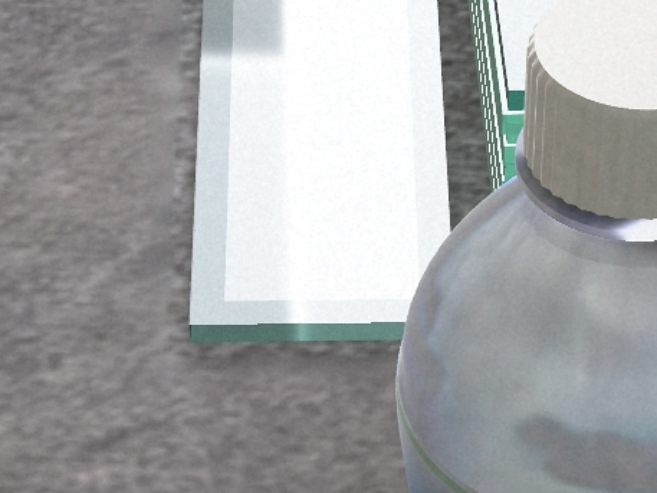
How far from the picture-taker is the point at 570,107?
393 mm

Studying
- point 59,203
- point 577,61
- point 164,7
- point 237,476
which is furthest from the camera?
point 164,7

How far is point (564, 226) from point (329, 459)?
0.817 feet

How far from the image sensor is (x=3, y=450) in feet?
2.151

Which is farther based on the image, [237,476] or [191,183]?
[191,183]

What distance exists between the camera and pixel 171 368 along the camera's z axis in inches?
26.57

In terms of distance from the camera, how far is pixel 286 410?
2.179 feet

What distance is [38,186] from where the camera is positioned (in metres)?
0.724

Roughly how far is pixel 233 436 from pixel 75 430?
3.6cm

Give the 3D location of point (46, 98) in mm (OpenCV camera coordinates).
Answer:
(-72, -38, 750)

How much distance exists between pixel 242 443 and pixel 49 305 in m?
0.065

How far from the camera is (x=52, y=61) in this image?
762mm

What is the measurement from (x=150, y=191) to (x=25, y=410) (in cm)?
8.0

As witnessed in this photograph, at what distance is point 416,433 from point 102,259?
280 millimetres

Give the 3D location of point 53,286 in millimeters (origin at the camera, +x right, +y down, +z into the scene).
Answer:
(-65, 10, 696)

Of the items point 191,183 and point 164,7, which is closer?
point 191,183

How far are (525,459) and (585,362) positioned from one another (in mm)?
17

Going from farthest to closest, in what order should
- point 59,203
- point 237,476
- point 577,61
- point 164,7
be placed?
point 164,7
point 59,203
point 237,476
point 577,61

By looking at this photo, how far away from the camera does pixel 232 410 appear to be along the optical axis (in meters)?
0.664

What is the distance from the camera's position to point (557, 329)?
410 millimetres

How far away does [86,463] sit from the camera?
652 millimetres

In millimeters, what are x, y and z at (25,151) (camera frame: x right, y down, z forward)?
(-76, -24, 734)

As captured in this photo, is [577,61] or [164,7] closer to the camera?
[577,61]
